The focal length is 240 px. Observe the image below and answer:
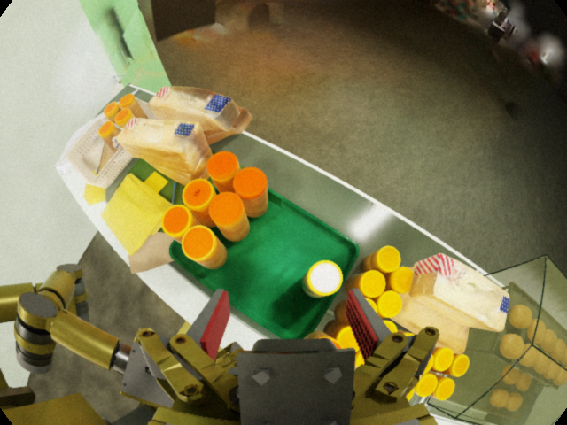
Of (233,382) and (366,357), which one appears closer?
(233,382)

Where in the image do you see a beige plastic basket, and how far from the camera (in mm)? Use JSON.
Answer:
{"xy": [83, 158], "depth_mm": 718}

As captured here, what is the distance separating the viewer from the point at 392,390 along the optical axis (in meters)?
0.066

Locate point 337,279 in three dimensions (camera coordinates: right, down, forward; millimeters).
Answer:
(106, 130, 439)

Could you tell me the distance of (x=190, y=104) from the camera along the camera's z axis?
1.752 feet

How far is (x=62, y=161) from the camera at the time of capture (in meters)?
0.666

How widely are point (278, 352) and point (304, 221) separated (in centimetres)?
57.7

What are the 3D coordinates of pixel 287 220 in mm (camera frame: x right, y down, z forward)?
(10, 20, 623)

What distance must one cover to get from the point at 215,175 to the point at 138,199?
32.2 centimetres

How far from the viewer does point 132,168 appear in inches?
27.26

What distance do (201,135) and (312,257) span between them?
1.327 feet

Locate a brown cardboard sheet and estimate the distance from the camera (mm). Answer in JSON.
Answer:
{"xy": [159, 248], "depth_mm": 591}

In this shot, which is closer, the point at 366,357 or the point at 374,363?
the point at 374,363

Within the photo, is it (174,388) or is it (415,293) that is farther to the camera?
(415,293)

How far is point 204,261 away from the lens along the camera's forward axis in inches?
18.59

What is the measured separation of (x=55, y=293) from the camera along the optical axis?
25.3cm

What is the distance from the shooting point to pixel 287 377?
0.045m

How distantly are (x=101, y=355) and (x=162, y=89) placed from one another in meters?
0.676

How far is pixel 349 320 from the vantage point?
14.7cm
